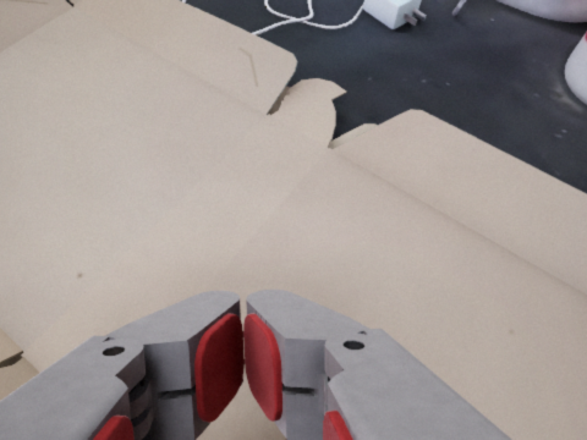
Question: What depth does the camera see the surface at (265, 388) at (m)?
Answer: Approx. 0.140 m

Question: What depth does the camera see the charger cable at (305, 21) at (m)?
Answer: Approx. 0.434 m

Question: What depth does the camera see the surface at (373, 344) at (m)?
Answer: Approx. 0.121 m

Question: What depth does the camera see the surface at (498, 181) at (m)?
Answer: Approx. 0.295 m

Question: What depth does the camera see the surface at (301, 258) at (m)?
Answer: Approx. 0.279 m

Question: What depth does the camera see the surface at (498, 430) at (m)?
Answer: Approx. 0.085 m

